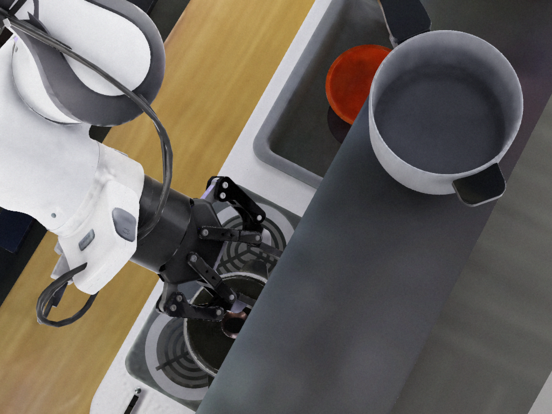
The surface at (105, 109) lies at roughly 88 cm from the camera.
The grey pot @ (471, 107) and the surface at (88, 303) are 38 cm apart.
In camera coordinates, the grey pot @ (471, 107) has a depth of 100 cm.
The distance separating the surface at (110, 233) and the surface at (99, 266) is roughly 3 cm.
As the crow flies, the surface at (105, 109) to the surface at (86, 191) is 10 cm.
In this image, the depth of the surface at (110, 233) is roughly 94 cm.
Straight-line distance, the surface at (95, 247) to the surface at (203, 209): 13 cm.
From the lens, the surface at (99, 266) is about 94 cm away.
